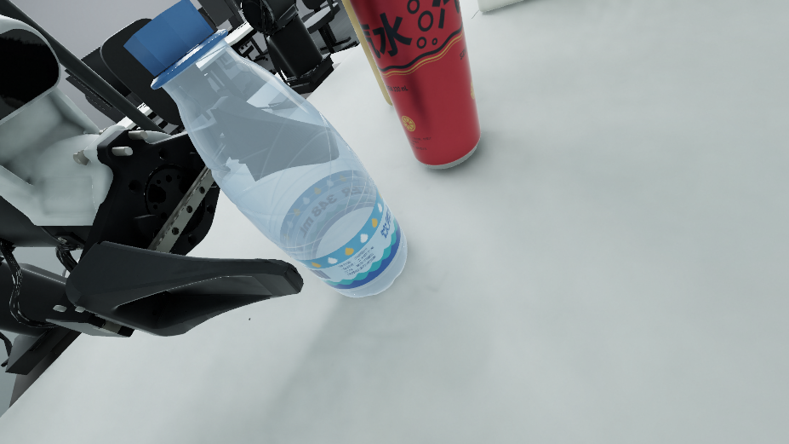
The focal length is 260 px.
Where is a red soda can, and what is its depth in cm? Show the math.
Pixel: (433, 96)
Edges: (376, 65), (467, 49)
Apparent span = √((467 - 376)² + (65 - 49)²) = 92 px
Physical span ≈ 5.6 cm
Distance = focal length × physical span / apparent span = 260 × 5.6 / 92 = 15.8 cm
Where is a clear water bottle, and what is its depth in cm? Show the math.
Pixel: (276, 163)
Edges: (225, 194), (316, 109)
Apparent span = √((316 - 225)² + (194 - 109)²) = 125 px
Physical span ≈ 5.2 cm
Distance = focal length × physical span / apparent span = 260 × 5.2 / 125 = 10.8 cm
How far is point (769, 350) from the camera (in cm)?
9.2
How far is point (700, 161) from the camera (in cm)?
13.7
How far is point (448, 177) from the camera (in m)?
0.210
